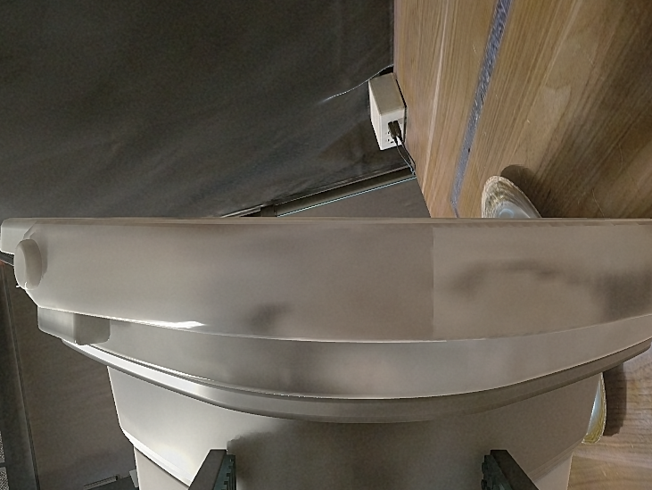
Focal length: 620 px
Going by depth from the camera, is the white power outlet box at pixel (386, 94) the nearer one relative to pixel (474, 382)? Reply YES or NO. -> NO.
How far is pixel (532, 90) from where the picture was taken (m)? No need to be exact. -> Maybe 0.48 meters.
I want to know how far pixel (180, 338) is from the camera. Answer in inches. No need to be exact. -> 6 inches or so.
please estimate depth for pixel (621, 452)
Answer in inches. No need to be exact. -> The depth is 21 inches.
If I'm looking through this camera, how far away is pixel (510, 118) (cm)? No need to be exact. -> The depth is 55 centimeters.
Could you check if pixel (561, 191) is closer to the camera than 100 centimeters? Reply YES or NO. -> YES.
